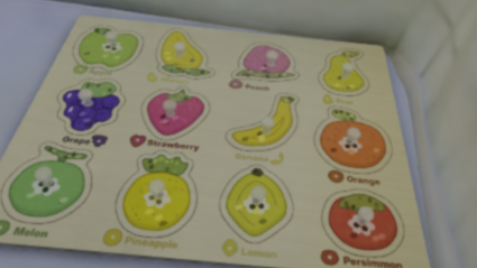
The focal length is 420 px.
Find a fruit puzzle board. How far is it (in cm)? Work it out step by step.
Pixel: (108, 151)
Endpoints: (18, 128), (408, 163)
Apparent size = √((408 - 18)² + (163 - 128)²) = 392 px
Actual size ≈ 30.2 cm
Depth = focal length · actual size / apparent size = 420 · 30.2 / 392 = 32.4 cm
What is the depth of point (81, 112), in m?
0.333
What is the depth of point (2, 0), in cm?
42.6
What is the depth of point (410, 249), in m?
0.283
